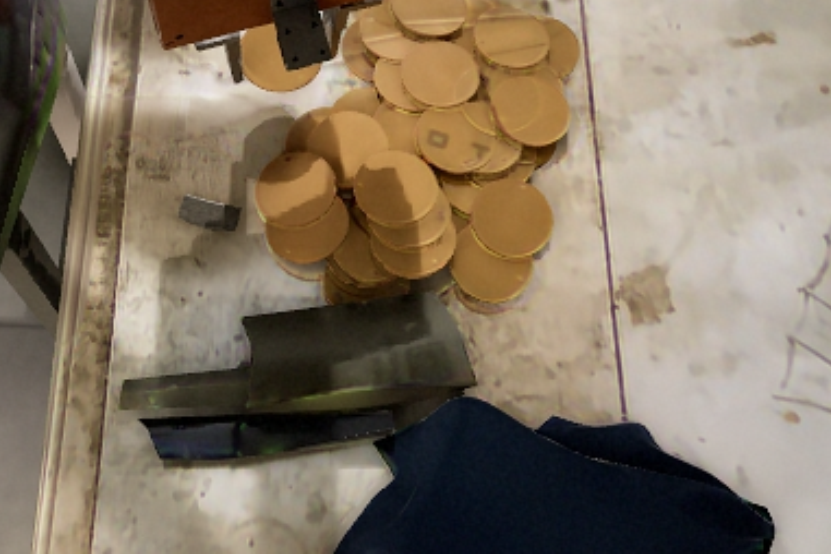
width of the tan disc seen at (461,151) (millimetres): 57
